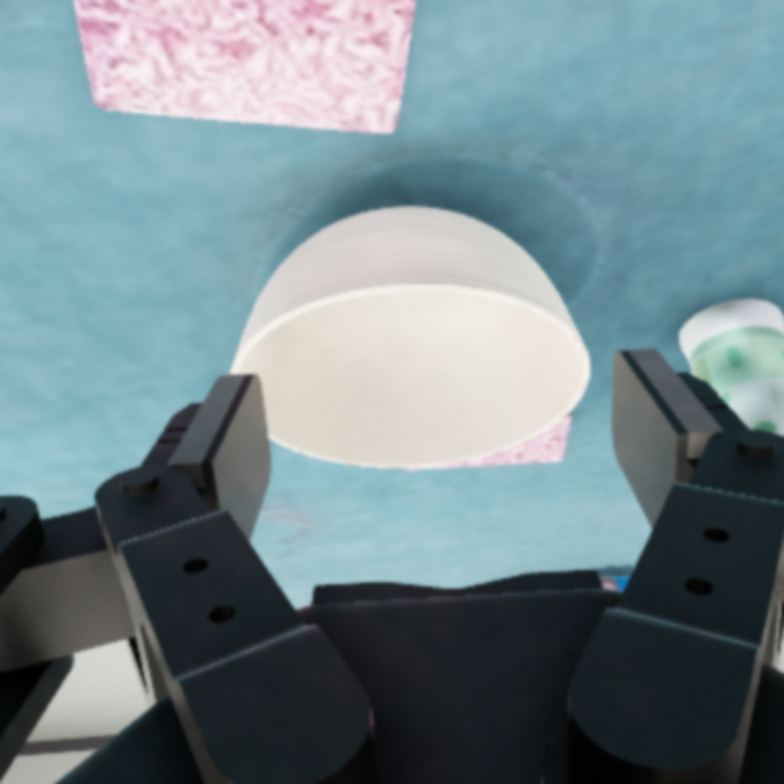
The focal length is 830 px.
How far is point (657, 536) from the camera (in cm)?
8.4
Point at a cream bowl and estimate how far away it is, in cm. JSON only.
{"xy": [445, 381], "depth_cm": 32.4}
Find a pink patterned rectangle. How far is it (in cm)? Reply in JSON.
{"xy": [200, 50], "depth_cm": 22.1}
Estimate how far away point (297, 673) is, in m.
0.065
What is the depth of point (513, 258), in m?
0.245
